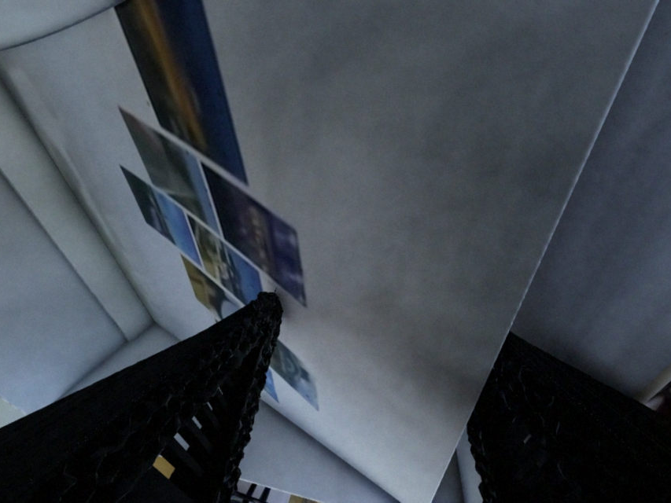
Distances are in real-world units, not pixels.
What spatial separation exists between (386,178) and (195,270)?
5.36 inches

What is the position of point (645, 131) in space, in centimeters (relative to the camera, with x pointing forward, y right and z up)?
(4.2, 6.3, 2.4)

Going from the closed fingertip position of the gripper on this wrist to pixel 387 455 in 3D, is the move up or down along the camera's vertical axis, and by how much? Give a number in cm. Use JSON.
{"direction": "down", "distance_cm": 7.0}

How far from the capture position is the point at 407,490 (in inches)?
4.32

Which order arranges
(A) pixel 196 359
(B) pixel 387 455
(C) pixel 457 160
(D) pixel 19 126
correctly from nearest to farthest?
(C) pixel 457 160 → (A) pixel 196 359 → (B) pixel 387 455 → (D) pixel 19 126

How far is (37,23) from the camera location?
0.10 metres

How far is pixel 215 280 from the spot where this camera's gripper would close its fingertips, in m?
0.09

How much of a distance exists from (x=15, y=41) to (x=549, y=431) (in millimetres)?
252

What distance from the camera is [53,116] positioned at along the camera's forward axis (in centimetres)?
14.9

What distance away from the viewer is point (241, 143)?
0.251 ft

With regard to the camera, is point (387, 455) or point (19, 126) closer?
point (387, 455)

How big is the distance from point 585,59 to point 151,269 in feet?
0.76

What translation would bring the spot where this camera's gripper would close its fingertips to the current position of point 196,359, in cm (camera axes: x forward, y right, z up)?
(-4.2, -4.5, -0.2)

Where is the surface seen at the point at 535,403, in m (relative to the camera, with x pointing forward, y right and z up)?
(0.046, 0.043, -0.032)

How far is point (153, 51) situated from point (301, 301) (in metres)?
0.10

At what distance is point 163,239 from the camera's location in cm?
15.3

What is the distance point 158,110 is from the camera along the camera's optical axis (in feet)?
0.32

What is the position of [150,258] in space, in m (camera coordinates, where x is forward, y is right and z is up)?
(0.178, -0.126, -0.005)

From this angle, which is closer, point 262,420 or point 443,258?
point 443,258

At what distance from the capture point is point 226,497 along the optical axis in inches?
2.84

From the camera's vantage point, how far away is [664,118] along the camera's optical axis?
1.52 inches

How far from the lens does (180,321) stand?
203 millimetres

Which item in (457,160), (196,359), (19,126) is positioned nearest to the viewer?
(457,160)

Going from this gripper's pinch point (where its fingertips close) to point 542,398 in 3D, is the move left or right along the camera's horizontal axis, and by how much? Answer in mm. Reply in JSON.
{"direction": "right", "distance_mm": 29}

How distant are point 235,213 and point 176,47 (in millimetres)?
52

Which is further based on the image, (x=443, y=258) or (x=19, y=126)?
(x=19, y=126)

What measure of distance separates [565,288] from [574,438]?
3.9cm
